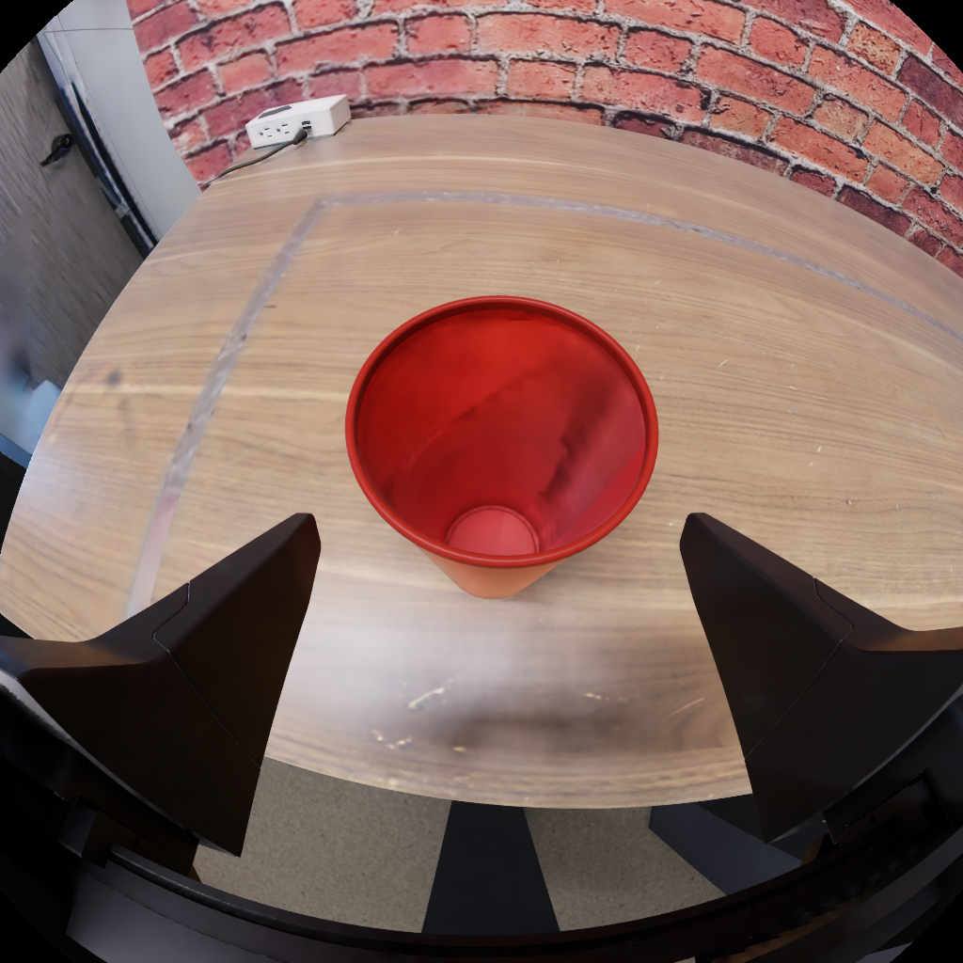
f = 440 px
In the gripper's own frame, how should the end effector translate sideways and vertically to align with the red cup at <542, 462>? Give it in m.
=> Right by 0.020 m and down by 0.023 m
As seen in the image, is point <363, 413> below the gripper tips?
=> No
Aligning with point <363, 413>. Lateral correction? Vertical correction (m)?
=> Left by 0.035 m and up by 0.020 m
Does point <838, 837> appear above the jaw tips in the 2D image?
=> No
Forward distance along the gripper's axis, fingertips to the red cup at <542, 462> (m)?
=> 0.081 m
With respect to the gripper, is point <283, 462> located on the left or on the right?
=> Left
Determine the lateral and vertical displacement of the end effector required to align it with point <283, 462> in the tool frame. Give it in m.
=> Left by 0.125 m and down by 0.053 m
